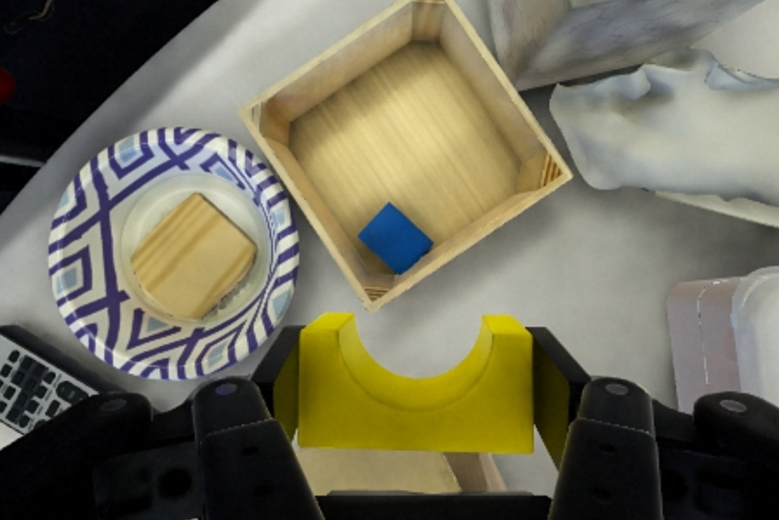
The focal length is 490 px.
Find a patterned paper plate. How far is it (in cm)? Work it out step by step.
Position in the image: (167, 169)
Opposite edges: (173, 126), (173, 380)
Apparent span = 380 − 126 = 254 px
Real span ≈ 14.9 cm
Distance = focal length × real span ÷ apparent span = 490 × 14.9 ÷ 254 = 28.7 cm
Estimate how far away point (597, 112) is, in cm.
27.0
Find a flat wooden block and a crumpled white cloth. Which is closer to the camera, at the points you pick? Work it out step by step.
Flat wooden block: at (216, 260), depth ≈ 31.5 cm
Crumpled white cloth: at (778, 162), depth ≈ 24.6 cm
Comparison: 24.6 < 31.5
Closer to the camera: crumpled white cloth
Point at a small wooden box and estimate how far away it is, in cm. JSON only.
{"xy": [367, 113], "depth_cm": 32.2}
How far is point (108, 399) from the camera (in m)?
0.09
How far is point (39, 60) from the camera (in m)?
1.10
